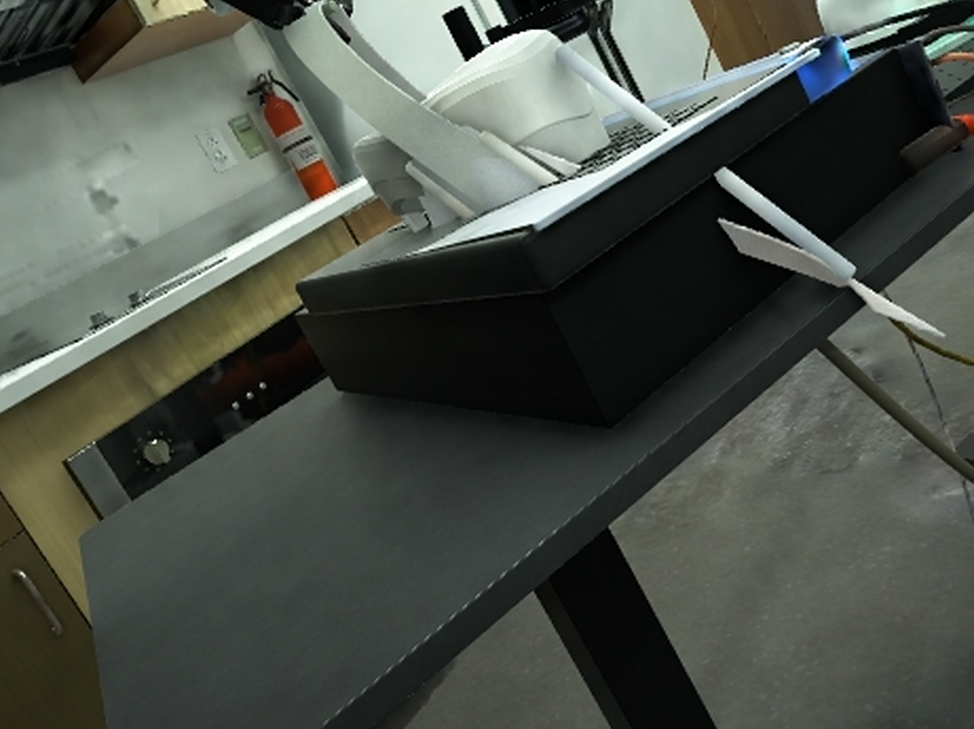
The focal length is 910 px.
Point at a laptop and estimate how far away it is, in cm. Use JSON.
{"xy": [476, 260], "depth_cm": 50.5}
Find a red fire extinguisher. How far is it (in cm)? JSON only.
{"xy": [309, 174], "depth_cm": 241.1}
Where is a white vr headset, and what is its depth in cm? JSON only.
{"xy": [518, 142], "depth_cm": 59.4}
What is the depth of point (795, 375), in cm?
217.8
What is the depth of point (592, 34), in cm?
226.7
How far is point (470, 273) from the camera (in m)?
0.52
